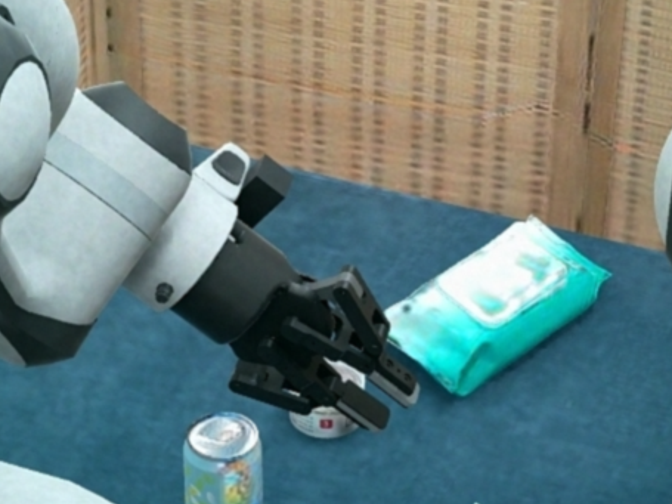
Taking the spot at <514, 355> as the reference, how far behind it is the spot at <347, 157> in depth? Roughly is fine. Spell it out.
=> Sixty-five centimetres.
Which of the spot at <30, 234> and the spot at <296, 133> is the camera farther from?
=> The spot at <296, 133>.
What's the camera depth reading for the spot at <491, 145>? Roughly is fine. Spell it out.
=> Two hundred eighty-three centimetres.
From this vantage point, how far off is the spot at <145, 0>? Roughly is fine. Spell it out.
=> Two hundred eighty-three centimetres.
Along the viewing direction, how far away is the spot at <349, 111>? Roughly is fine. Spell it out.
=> Two hundred eighty-five centimetres.
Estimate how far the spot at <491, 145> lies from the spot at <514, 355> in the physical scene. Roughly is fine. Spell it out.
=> Sixty-two centimetres.
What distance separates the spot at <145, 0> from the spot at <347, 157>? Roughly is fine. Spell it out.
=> Twenty-seven centimetres.
